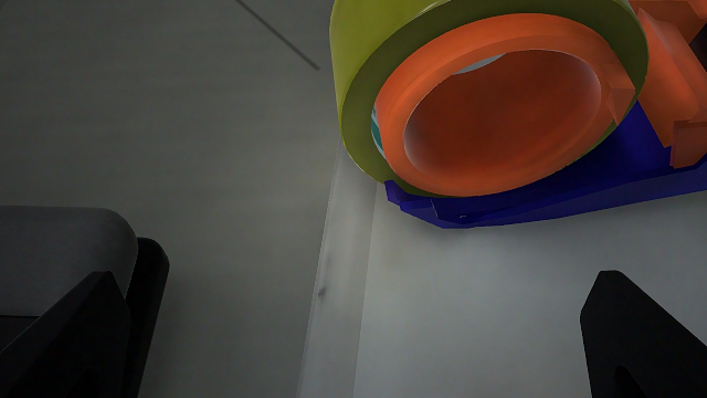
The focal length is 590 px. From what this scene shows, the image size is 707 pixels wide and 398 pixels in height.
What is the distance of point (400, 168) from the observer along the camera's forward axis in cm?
19.2

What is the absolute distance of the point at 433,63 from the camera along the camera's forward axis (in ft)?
0.516

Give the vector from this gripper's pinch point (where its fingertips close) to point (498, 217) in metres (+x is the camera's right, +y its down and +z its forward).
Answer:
(0.054, -0.009, 0.117)

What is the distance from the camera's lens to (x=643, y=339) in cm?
8.3

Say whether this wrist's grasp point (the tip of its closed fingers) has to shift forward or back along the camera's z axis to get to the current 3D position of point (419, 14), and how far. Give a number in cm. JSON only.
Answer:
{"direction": "forward", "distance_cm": 4.9}

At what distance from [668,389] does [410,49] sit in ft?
0.359

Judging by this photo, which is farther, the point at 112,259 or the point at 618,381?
the point at 112,259

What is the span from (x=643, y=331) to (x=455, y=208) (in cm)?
14.0

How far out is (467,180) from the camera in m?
0.207

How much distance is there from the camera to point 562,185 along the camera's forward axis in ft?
0.740

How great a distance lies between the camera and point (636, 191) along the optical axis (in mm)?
215

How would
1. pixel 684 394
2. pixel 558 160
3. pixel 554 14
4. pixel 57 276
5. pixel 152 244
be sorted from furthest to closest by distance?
pixel 152 244
pixel 57 276
pixel 558 160
pixel 554 14
pixel 684 394

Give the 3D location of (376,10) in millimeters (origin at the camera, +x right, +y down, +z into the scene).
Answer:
(6, -53, 164)

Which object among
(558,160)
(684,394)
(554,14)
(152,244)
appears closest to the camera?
(684,394)

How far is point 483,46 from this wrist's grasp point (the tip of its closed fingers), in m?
0.082

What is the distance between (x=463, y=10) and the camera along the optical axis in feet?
0.496

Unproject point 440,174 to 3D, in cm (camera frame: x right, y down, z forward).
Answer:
(3.0, -0.9, 20.4)

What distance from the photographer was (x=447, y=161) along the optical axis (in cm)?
21.0

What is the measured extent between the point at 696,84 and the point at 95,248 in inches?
20.92

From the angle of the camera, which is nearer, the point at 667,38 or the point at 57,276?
the point at 667,38

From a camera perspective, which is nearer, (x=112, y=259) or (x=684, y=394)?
(x=684, y=394)

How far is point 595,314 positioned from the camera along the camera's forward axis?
0.099 meters

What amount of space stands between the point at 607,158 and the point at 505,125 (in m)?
0.048

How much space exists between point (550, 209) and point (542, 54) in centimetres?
5.7

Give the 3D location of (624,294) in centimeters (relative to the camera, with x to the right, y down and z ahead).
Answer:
(4.1, 1.5, 8.9)

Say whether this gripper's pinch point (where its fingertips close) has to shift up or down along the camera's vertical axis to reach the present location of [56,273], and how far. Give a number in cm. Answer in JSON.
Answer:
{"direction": "down", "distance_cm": 5.4}

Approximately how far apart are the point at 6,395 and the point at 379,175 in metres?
0.150
